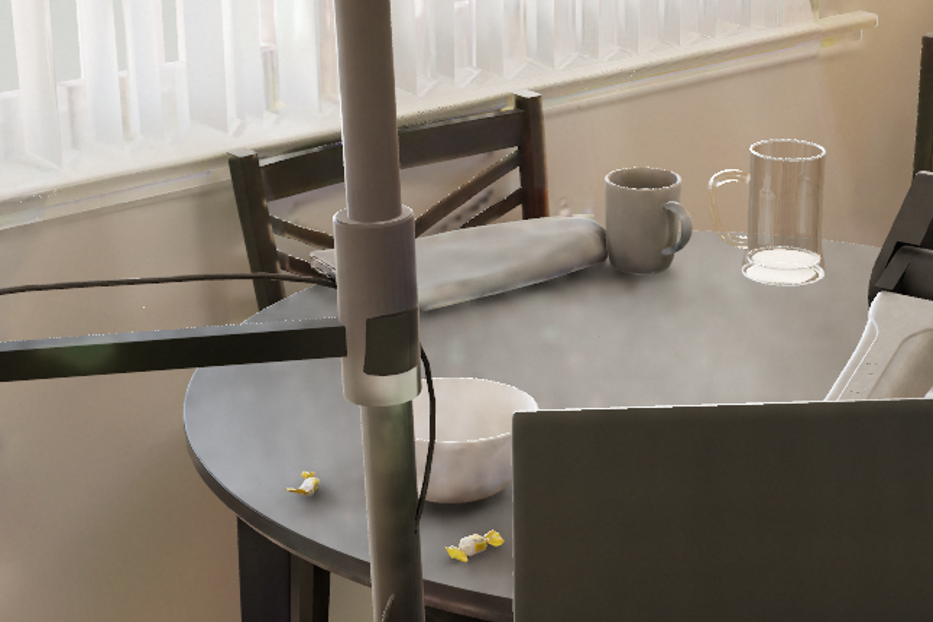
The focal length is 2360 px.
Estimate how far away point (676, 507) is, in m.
1.244
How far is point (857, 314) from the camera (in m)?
2.672
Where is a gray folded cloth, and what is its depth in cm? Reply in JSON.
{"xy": [473, 261], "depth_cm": 272.4}
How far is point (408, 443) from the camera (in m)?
1.348
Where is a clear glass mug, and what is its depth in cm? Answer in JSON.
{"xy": [793, 193], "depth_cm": 271.7}
